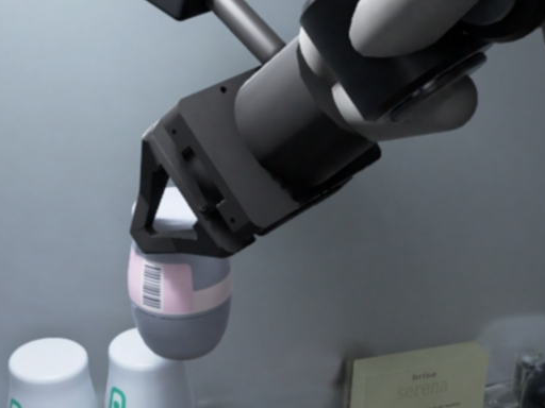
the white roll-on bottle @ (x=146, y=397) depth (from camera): 64 cm
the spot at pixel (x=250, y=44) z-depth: 48 cm
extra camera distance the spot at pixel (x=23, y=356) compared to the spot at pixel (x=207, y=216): 16 cm
